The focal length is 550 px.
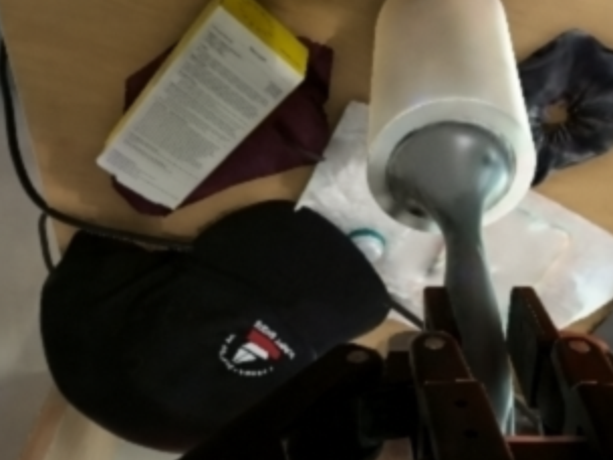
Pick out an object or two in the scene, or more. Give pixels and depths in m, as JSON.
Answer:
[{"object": "white lint roller", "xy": [466, 148], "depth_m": 0.199}]

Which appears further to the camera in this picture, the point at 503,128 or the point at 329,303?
the point at 329,303

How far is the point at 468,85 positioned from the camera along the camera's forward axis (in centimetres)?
19.6

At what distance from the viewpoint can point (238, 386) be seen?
43.5 centimetres

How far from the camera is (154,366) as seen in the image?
0.41 m

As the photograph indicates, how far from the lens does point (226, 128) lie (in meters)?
0.33

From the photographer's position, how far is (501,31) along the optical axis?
0.24 metres

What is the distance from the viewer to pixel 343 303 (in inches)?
16.42

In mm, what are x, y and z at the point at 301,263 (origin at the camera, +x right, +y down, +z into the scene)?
(-2, 26, 403)

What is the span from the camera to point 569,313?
440 millimetres

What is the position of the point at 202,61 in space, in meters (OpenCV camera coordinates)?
(-0.049, -0.082, 0.302)

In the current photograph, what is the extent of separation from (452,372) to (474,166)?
0.11 meters

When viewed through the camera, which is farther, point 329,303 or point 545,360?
point 329,303

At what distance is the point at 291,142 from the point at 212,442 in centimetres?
27.5

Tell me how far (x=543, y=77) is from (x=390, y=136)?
0.488 ft

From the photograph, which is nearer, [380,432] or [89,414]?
[380,432]

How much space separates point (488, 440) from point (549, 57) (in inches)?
10.70

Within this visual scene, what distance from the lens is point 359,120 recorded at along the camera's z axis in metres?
0.35
